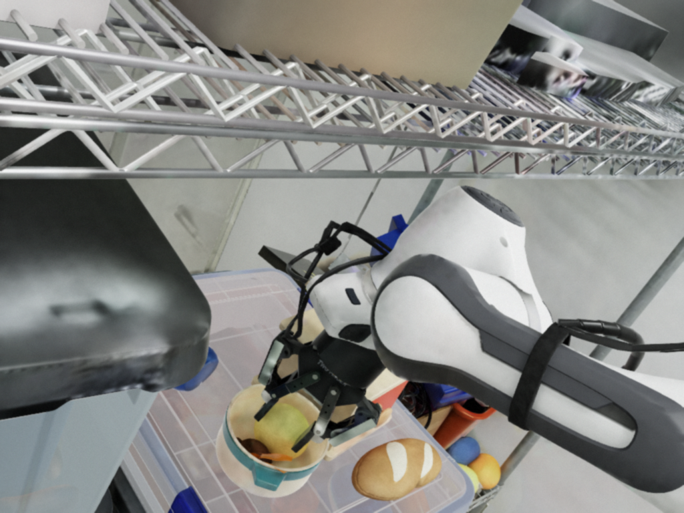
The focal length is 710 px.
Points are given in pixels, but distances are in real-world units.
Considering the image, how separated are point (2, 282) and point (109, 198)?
0.173 meters

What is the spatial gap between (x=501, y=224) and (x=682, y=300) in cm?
82.5

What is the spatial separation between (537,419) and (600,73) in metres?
0.429

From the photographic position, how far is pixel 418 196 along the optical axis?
167.1cm

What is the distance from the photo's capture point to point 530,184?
146.7 cm

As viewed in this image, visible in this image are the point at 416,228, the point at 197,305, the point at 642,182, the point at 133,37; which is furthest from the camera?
the point at 642,182

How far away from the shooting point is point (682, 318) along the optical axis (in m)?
1.281

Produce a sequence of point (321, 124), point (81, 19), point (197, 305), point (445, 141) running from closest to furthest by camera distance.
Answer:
point (81, 19), point (321, 124), point (445, 141), point (197, 305)

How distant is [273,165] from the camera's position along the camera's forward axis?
2.019 m

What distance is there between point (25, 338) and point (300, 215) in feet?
4.847

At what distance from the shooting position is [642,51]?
1112 mm

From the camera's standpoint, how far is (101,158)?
335mm

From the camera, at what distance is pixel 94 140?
77.0 centimetres

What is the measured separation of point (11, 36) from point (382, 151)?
2.768 ft

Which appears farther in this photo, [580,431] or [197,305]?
[197,305]

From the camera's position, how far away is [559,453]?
4.836 feet

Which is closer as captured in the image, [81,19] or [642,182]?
[81,19]

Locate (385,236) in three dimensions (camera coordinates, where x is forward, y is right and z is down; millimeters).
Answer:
(1329, 81, -38)

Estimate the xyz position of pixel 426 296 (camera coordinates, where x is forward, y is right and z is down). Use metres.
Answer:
(0.525, 0.063, 0.030)

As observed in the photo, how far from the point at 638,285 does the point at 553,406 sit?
96.0 cm

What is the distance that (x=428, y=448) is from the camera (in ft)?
2.916

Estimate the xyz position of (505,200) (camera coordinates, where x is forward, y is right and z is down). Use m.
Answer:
(1.510, 0.350, -0.120)

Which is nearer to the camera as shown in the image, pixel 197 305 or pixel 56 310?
pixel 56 310
